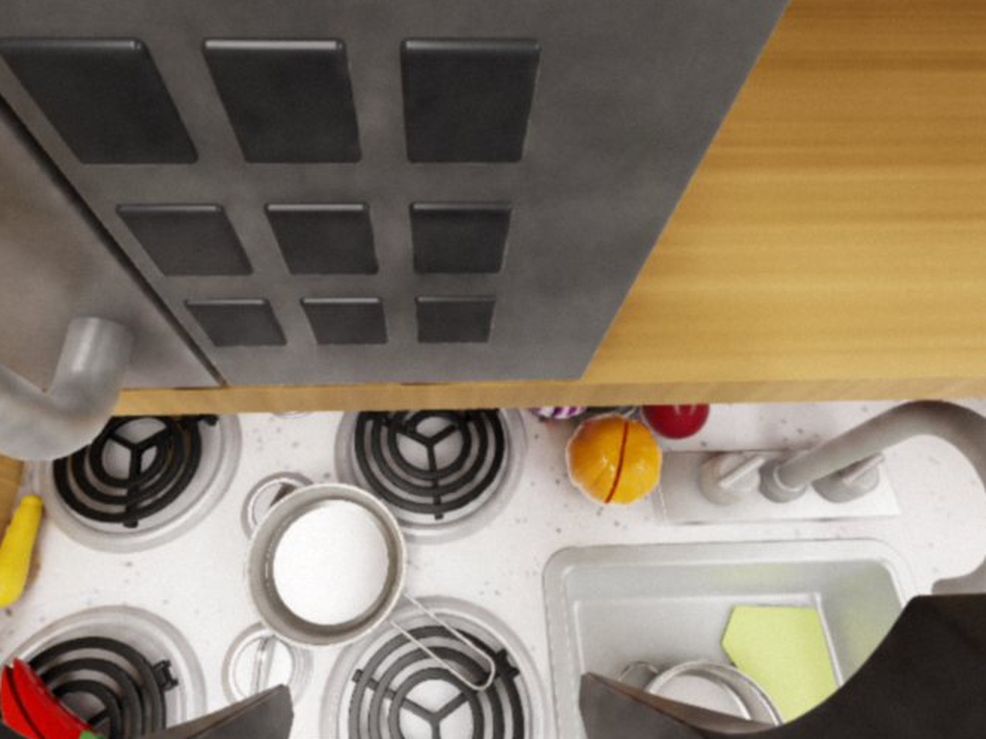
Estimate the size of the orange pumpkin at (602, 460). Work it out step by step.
True size ≈ 6.1 cm
Opposite edges: (567, 460), (661, 460)
Size in the image = 661 - 567 = 94 px
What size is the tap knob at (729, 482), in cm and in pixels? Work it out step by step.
True size ≈ 3.5 cm
Opposite edges: (728, 505), (731, 452)
Size in the image = √((731 - 728)² + (505 - 452)²) = 53 px
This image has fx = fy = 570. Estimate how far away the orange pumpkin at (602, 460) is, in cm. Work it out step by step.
Distance = focal length × true size / size in the image = 570 × 6.1 / 94 = 37.0 cm
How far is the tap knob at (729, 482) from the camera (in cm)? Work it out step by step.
Distance = focal length × true size / size in the image = 570 × 3.5 / 53 = 37.6 cm
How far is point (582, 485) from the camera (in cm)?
37.9
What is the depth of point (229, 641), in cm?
36.1
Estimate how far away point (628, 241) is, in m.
0.083
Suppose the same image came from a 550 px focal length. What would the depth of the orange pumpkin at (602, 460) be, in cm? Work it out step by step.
Distance = focal length × true size / size in the image = 550 × 6.1 / 94 = 35.7 cm
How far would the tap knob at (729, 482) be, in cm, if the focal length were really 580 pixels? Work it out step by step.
Distance = focal length × true size / size in the image = 580 × 3.5 / 53 = 38.3 cm
